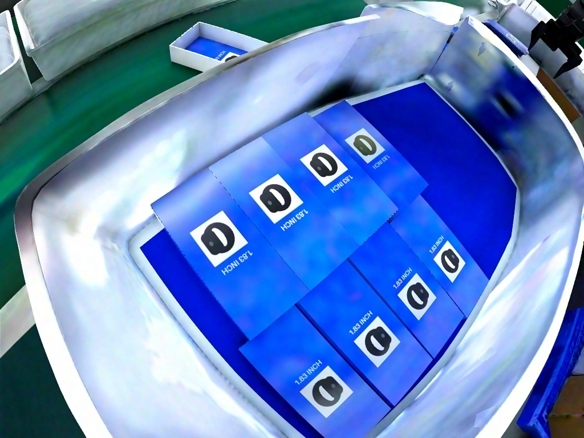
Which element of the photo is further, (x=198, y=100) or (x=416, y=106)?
(x=416, y=106)

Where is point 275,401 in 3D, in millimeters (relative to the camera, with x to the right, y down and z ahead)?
(-14, 155, 220)

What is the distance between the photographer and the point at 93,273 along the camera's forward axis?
0.156 metres

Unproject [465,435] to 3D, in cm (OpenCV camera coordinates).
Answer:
(10.9, 13.6, 13.0)

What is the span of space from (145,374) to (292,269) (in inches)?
5.31

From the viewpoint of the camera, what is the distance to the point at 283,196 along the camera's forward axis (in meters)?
0.256

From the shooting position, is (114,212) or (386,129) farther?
(386,129)

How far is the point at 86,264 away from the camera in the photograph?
15.4 centimetres

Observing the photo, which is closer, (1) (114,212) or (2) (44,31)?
(1) (114,212)

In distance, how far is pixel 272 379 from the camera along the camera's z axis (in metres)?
0.217

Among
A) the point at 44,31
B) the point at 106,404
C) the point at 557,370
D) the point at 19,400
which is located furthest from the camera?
the point at 557,370

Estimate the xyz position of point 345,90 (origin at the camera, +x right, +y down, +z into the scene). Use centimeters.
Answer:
(6.5, -15.7, 33.9)

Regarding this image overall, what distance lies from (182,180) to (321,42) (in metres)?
0.163

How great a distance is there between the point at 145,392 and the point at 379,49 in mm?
374

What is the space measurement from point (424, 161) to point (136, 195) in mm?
325

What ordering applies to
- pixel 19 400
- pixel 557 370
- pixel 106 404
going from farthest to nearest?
pixel 557 370 > pixel 19 400 > pixel 106 404

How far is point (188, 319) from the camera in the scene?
23.3 centimetres

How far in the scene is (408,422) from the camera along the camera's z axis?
20.4cm

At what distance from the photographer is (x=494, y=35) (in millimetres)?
256

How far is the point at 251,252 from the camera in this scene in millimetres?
232

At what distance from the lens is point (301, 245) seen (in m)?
0.243

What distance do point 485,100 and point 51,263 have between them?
1.672 feet

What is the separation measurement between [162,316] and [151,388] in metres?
0.082
